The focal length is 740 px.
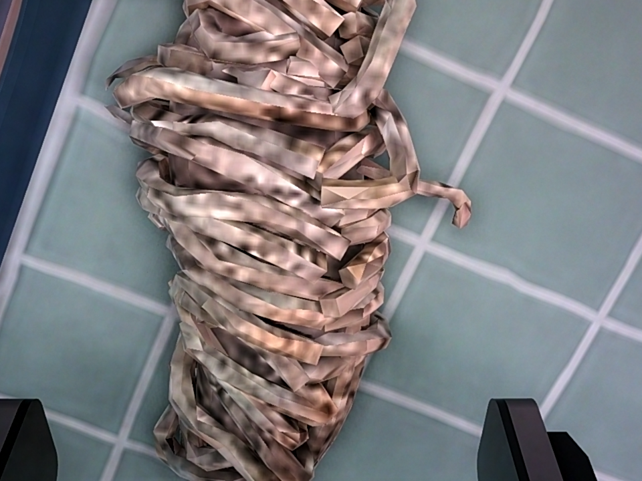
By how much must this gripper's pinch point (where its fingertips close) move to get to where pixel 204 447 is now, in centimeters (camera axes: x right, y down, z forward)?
(-1.6, 1.3, 2.8)

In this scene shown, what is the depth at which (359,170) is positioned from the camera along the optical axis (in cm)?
14.2

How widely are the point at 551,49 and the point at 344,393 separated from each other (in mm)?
86

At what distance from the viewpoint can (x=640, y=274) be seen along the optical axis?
0.586 ft

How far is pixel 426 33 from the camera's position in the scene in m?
0.159

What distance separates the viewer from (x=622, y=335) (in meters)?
0.183

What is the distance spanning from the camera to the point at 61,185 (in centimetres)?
16.7

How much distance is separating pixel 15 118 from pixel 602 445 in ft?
0.541

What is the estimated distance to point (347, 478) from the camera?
7.58 inches

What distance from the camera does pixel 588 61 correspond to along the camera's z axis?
0.535ft

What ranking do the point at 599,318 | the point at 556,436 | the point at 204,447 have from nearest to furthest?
the point at 556,436
the point at 204,447
the point at 599,318

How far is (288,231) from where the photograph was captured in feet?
0.429

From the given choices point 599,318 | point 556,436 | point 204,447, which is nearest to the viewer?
point 556,436

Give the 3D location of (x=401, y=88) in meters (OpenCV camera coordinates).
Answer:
(0.018, -0.033, 0.163)

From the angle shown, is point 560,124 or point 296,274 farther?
point 560,124

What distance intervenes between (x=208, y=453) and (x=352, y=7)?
9.7 centimetres

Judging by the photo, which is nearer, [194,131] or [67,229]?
[194,131]

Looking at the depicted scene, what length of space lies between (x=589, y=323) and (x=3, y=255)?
14.3 cm

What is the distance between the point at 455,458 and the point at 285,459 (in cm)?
5.9

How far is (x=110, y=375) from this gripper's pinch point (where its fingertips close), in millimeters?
63

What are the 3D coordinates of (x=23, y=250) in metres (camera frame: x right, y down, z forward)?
(-0.069, 0.002, 0.171)

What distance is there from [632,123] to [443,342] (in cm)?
6.6

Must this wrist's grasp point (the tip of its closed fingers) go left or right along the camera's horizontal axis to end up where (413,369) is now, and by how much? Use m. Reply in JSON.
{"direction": "right", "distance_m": 0.033}

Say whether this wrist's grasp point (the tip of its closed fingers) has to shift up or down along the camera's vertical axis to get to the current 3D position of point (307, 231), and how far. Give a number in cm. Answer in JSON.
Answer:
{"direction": "up", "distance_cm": 3.4}

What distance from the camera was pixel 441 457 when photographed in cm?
19.1

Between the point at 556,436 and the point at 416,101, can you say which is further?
the point at 416,101

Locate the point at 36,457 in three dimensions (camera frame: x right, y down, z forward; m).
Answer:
(-0.048, 0.037, 0.124)
